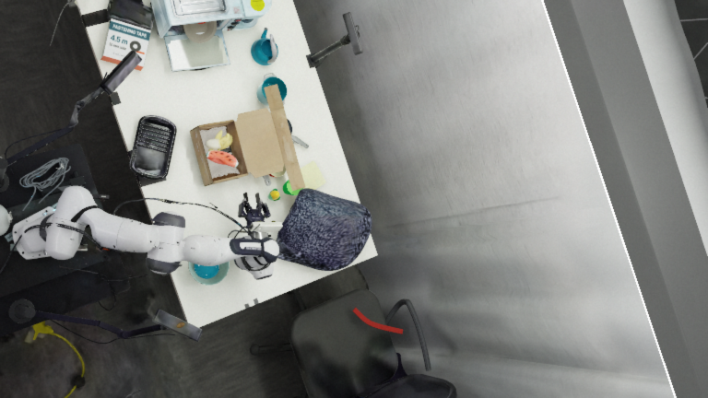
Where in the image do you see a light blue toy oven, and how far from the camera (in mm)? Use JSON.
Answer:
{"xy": [218, 56], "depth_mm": 3262}

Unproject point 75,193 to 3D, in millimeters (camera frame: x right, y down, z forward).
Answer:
(-938, -20, 2629)

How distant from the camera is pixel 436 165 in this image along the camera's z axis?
3.380m

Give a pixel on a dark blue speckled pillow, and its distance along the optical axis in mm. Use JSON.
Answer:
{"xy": [323, 226], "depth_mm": 3249}

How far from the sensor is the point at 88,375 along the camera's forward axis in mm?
3667

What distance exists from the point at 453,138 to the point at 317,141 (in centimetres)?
62.6

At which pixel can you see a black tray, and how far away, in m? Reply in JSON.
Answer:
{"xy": [151, 145], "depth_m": 3.144}

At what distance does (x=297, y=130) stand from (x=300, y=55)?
0.341 m

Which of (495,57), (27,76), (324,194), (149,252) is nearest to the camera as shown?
(149,252)

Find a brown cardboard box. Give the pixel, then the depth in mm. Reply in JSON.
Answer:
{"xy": [270, 152], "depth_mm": 3245}

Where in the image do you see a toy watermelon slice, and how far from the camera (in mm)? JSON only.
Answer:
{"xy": [217, 158], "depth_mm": 3171}

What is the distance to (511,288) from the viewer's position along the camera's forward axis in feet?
10.620

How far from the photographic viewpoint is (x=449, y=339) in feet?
12.447

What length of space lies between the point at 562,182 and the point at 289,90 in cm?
130.2

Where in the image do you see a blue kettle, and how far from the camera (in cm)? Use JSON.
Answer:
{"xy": [260, 53], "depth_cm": 333.8}

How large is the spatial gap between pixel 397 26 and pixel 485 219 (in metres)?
0.897

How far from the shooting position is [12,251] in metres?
2.866

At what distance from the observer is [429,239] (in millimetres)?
3611

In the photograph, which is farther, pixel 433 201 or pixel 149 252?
pixel 433 201

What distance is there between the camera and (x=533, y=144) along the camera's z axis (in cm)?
281.7

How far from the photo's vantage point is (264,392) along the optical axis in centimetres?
403.8

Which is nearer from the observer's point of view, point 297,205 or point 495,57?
point 495,57

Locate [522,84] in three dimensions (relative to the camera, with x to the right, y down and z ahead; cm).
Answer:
(59.5, -40.6, 276.7)
